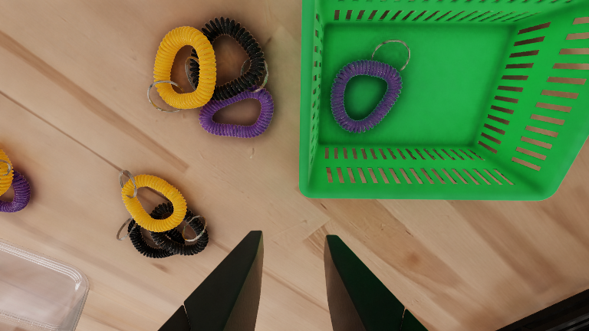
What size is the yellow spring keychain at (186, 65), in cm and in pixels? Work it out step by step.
True span: about 6.1 cm
Endpoints: (175, 112), (196, 29)
Apparent span = sqrt((196 - 175)^2 + (112 - 29)^2) = 86 px
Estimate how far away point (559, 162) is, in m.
0.132
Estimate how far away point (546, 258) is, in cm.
24.1
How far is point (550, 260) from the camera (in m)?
0.242
